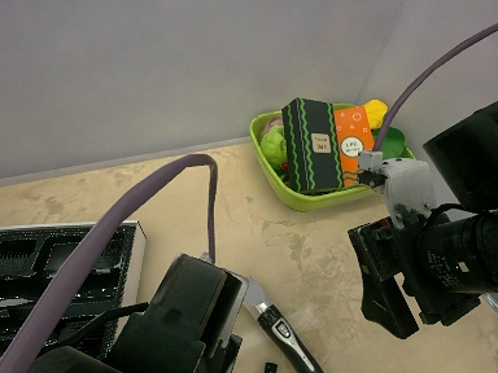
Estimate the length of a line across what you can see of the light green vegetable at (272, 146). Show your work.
Real size: about 5.3 cm
Edges: (260, 148), (286, 145)
Apparent size = sqrt((286 - 260)^2 + (148 - 145)^2) = 26 px
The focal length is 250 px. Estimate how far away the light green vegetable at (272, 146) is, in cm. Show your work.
Depth = focal length * real size / apparent size = 250 * 5.3 / 26 = 51.0 cm
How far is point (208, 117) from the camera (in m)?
0.58
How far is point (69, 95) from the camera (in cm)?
43.8
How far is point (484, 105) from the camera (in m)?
0.46
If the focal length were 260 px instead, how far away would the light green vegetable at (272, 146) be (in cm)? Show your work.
Depth = focal length * real size / apparent size = 260 * 5.3 / 26 = 53.0 cm
